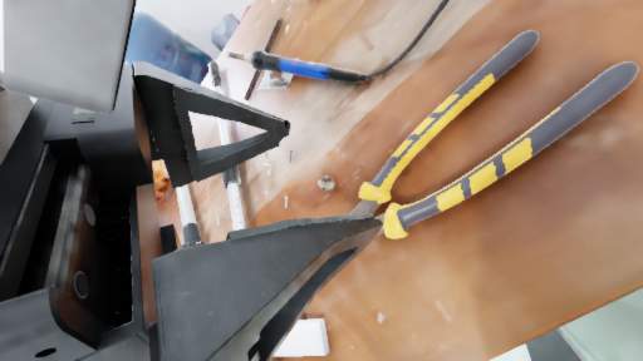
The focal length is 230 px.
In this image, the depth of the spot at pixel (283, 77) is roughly 312 mm.
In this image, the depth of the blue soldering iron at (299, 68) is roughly 253 mm.
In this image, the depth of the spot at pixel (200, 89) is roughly 116 mm.
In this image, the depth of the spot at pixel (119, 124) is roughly 69 mm.
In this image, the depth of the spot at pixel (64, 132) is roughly 62 mm.
